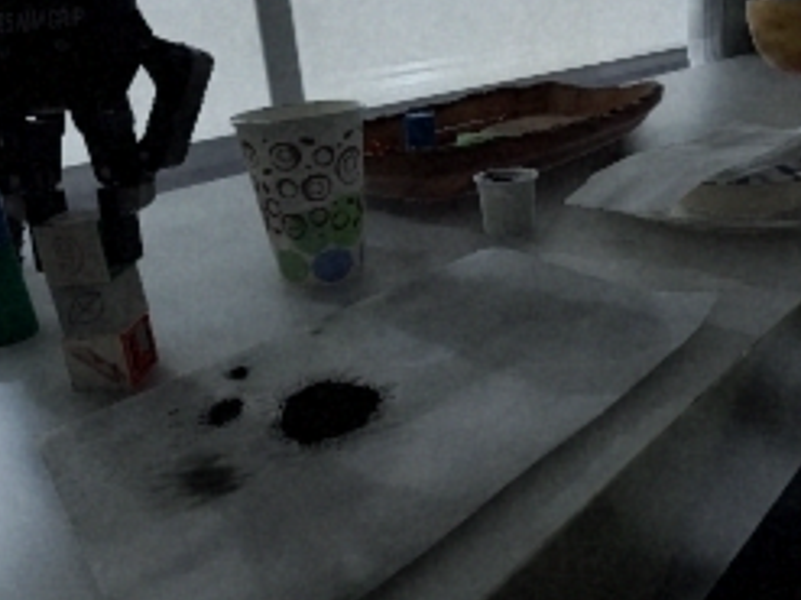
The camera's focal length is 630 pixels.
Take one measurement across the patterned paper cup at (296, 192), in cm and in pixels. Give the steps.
Physical size: about 13.2 cm
Endpoints: (296, 104), (296, 287)
Size in pixels = 287 - 104 = 183 px
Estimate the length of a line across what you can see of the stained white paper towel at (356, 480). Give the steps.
Physical size: about 25.5 cm
Endpoints: (104, 593), (697, 329)
Size in pixels = sqrt((697 - 104)^2 + (593 - 329)^2) = 649 px
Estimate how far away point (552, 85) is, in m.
0.927
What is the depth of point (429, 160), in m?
0.524
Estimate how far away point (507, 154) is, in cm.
56.4
